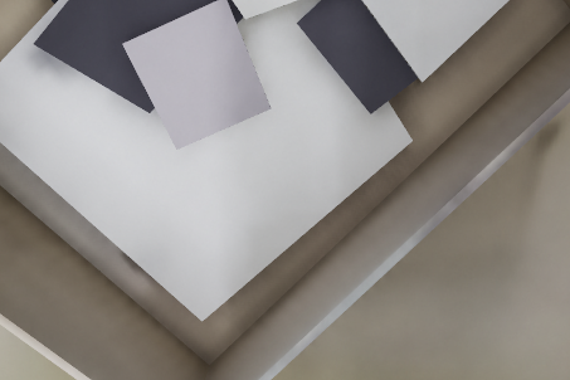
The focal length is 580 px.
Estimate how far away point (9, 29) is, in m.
0.211
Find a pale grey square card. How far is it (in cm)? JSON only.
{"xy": [180, 79], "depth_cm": 20.1}
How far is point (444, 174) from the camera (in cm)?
19.1
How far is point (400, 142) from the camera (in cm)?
22.0
